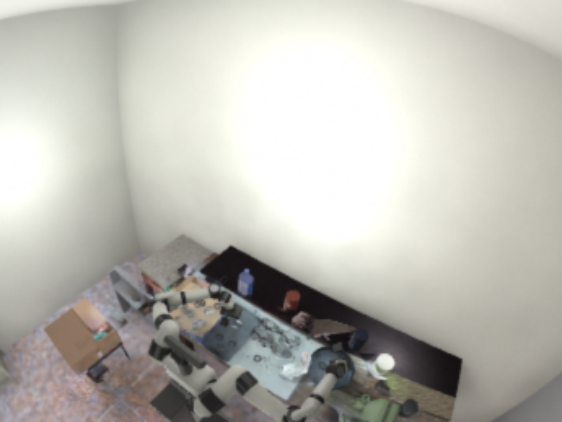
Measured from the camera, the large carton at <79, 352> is 1.6 meters away.
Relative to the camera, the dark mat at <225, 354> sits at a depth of 1.4 meters.
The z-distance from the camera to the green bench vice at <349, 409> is 1.1 meters.
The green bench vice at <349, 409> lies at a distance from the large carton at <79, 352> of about 1.9 meters.
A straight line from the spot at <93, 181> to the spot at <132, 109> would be 0.8 meters long.
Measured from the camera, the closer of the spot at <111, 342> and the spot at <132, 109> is the spot at <111, 342>.
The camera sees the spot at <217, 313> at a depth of 1.7 meters.
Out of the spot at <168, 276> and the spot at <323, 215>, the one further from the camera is the spot at <168, 276>.
